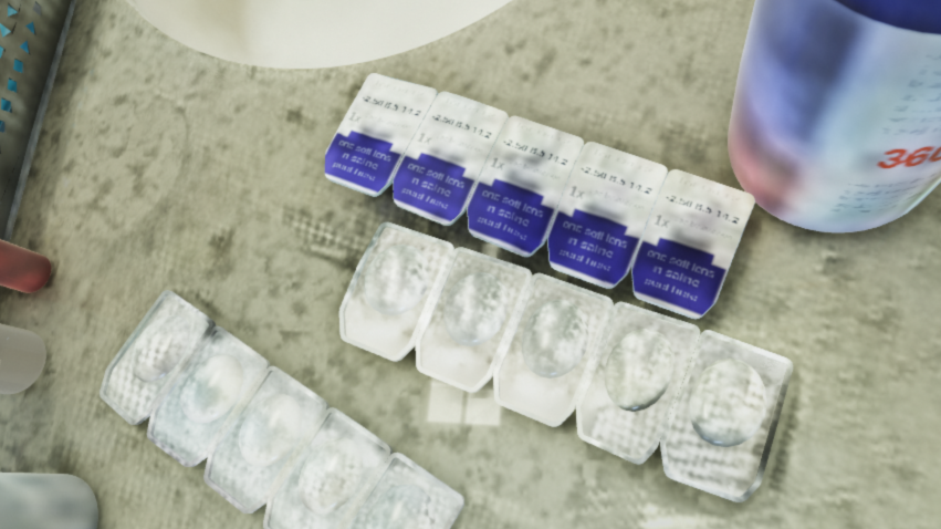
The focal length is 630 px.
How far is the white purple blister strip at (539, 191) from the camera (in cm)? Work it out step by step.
True span ≈ 14.5 cm
Edge pixels: (340, 122), (732, 259)
Apparent span = √((732 − 340)² + (259 − 122)²) = 415 px
Depth = focal length × true span ÷ apparent span = 630 × 14.5 ÷ 415 = 22.0 cm
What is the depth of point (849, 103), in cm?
14.0
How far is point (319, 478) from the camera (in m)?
0.209
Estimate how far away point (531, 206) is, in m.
0.208
